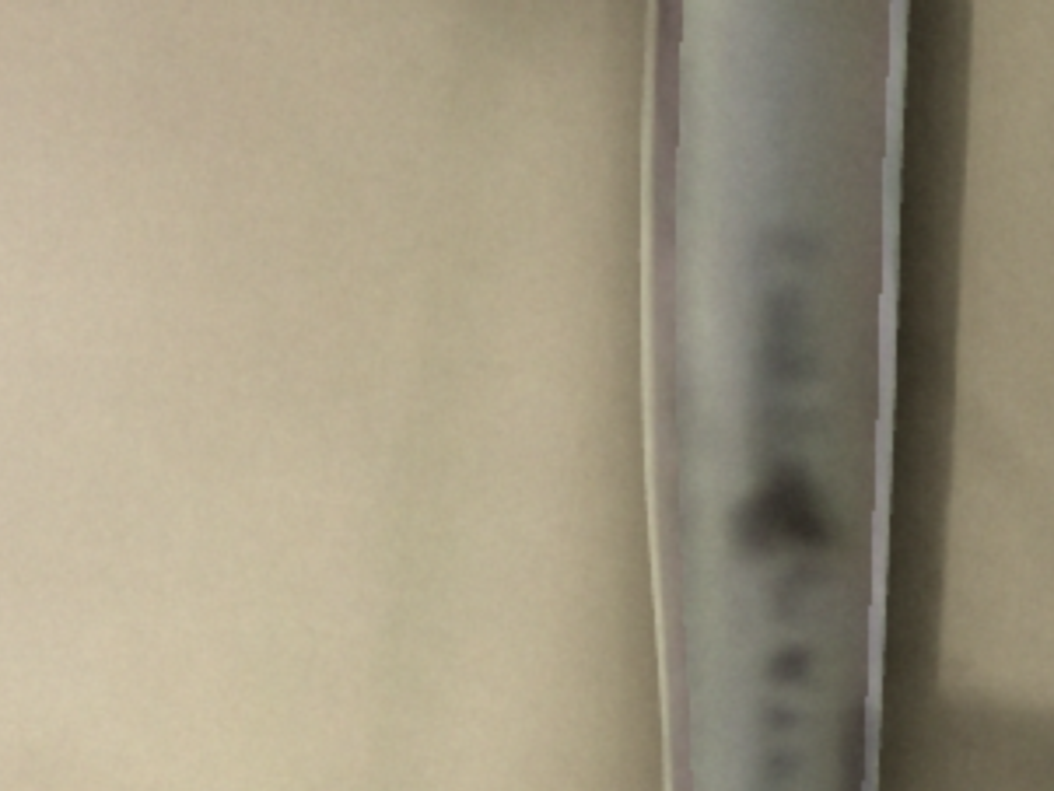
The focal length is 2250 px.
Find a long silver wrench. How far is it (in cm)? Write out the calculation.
Position in the image: (768, 649)
Edges: (655, 625), (885, 633)
Apparent size = sqrt((885 - 655)^2 + (633 - 625)^2) = 230 px
Actual size: about 1.6 cm
Distance = focal length * actual size / apparent size = 2250 * 1.6 / 230 = 15.7 cm
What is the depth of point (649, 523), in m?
0.158
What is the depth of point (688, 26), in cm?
13.2
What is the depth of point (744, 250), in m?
0.140
